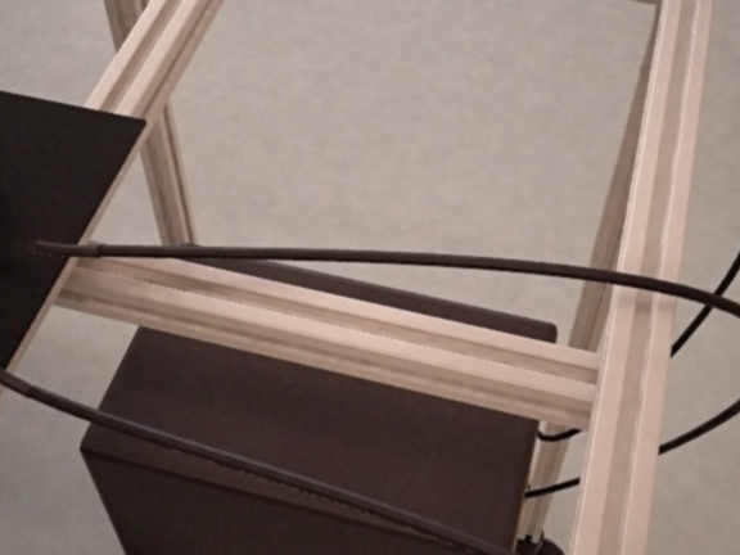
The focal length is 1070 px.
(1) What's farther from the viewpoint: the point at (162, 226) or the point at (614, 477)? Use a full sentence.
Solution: Looking at the point at (162, 226) and the point at (614, 477), the one further back is the point at (162, 226).
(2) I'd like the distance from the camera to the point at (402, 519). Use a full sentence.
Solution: The picture puts the point at (402, 519) at a depth of 27.6 centimetres.
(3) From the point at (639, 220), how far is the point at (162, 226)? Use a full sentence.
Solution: Taking depth into account, the point at (639, 220) and the point at (162, 226) are 45.5 centimetres apart.
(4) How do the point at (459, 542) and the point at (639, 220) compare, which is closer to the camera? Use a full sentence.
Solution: Between the point at (459, 542) and the point at (639, 220), the one more in the foreground is the point at (459, 542).
